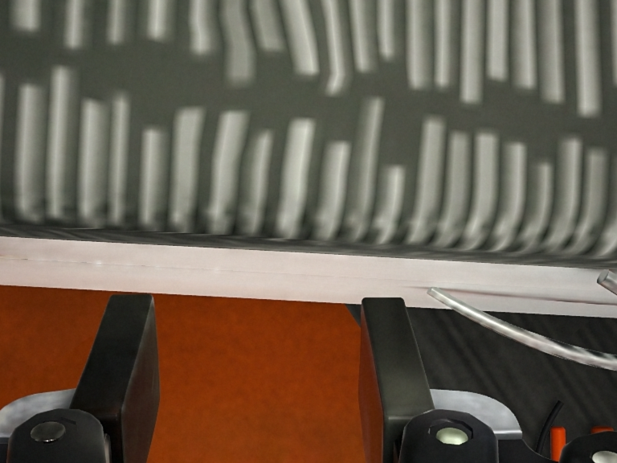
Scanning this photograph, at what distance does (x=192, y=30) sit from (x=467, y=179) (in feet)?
0.179

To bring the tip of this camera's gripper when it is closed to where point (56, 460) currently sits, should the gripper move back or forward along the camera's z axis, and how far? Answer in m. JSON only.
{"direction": "back", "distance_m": 0.054}

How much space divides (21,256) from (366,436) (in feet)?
0.654

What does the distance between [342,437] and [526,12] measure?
612mm

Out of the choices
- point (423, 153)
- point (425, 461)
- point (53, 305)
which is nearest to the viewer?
point (425, 461)

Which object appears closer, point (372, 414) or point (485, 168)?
point (372, 414)

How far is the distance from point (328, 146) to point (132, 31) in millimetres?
39

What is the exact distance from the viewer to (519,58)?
0.165 m

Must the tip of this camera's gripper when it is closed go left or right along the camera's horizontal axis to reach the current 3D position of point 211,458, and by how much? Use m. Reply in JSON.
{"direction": "left", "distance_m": 0.068}

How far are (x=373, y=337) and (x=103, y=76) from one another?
0.205 ft

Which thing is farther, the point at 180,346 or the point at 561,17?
the point at 180,346

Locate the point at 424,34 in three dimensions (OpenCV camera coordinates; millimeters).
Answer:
(21, -35, 162)

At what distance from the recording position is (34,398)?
0.130 m

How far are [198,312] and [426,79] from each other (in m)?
0.582

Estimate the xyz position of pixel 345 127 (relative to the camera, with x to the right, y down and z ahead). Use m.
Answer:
(0.006, -0.018, 0.159)

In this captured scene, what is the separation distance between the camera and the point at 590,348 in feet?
2.577

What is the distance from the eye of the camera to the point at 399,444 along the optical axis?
0.123 meters

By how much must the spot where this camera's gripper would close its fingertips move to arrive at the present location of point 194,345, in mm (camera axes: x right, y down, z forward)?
(-83, 71, 562)

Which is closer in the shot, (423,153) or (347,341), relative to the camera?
(423,153)

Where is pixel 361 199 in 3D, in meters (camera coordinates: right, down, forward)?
(0.009, -0.006, 0.159)

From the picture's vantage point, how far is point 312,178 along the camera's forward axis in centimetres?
15.7

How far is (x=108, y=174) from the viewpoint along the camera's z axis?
152mm

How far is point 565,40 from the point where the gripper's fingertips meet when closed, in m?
0.078

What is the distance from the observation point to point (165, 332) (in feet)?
2.363

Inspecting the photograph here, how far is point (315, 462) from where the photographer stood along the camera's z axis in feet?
2.413

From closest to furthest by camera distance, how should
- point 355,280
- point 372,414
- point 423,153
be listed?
point 372,414 → point 423,153 → point 355,280

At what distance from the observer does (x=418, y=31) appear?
16.2 centimetres
